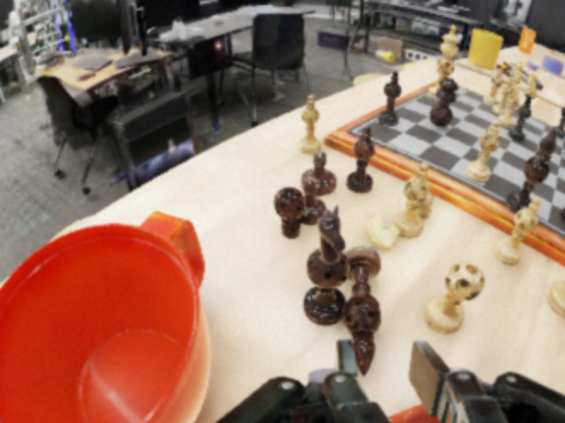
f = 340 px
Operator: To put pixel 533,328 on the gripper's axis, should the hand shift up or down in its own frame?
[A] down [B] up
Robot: [A]
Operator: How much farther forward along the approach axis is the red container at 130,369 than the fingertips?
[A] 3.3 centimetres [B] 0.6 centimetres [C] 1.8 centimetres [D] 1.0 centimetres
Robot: [A]
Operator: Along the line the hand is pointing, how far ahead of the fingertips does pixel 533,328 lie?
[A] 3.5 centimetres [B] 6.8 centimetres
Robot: [B]
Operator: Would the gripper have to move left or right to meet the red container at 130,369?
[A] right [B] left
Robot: [B]
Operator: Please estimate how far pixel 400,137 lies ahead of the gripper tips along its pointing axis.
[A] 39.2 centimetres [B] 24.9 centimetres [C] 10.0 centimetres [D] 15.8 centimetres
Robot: [B]
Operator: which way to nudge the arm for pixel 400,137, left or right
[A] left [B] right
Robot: [B]
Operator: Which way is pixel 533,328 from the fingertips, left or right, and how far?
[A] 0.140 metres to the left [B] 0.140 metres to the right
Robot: [B]
